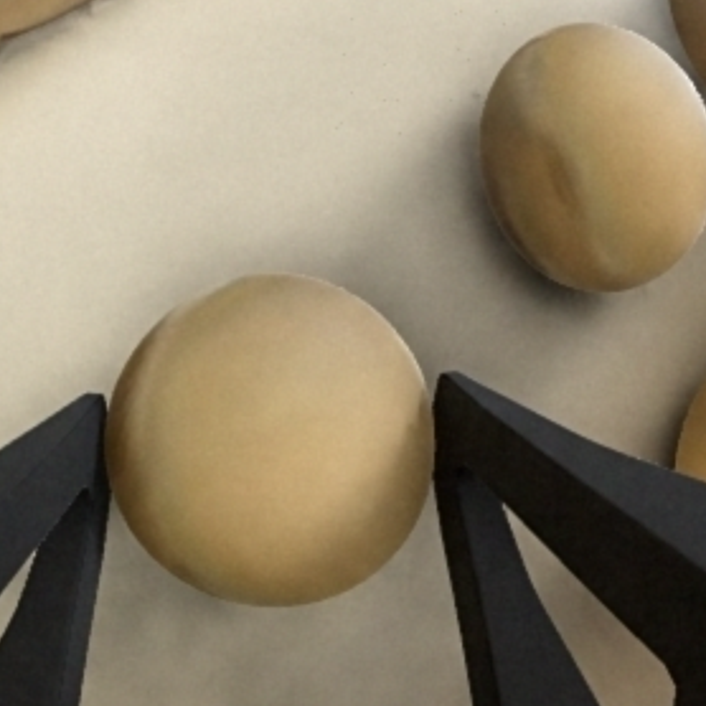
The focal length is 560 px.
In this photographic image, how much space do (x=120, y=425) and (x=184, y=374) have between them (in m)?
0.01

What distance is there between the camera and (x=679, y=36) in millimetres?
119

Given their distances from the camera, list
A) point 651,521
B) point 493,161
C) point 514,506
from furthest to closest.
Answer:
1. point 493,161
2. point 514,506
3. point 651,521

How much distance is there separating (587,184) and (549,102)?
0.01 m

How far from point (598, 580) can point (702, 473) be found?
0.295ft

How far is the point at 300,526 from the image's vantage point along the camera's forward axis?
0.07m

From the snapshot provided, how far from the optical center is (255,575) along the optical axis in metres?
0.07

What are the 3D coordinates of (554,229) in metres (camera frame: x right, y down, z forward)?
(0.036, -0.020, 0.094)

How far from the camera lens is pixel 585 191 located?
87mm

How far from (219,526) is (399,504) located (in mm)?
25

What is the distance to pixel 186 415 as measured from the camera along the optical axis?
69mm

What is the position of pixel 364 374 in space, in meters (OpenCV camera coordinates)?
(0.002, 0.003, 0.077)

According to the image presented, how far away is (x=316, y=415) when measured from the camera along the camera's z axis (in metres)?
0.07

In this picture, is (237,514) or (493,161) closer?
(237,514)

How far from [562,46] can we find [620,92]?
14 mm

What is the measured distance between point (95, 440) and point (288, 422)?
29 mm

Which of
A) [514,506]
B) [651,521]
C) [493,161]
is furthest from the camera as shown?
[493,161]

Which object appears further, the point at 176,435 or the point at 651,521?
the point at 176,435

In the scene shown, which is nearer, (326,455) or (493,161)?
(326,455)

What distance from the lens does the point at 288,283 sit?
8.3 cm

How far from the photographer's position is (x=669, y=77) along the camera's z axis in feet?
0.28

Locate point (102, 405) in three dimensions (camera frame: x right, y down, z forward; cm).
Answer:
(-3.6, 0.9, 7.8)

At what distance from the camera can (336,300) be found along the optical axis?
0.273ft
